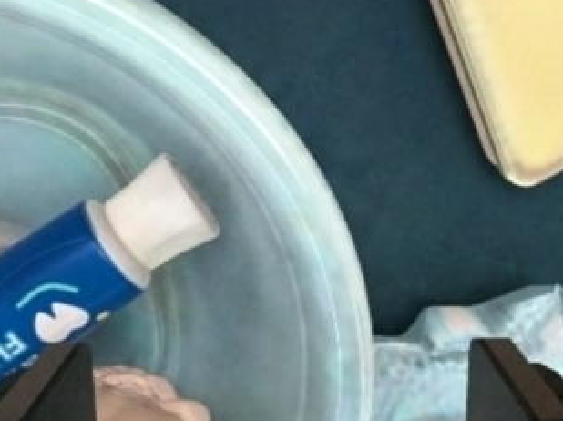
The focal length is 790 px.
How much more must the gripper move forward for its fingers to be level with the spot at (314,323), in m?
0.079
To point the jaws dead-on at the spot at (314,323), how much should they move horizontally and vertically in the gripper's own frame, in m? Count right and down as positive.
(0.009, 0.016)
